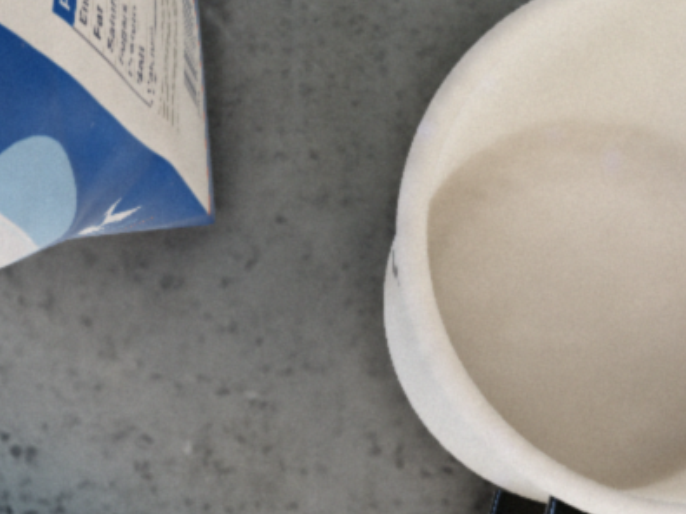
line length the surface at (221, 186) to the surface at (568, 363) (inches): 3.5
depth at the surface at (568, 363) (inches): 11.8
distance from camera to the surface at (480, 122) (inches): 10.5
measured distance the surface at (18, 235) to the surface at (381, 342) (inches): 4.5
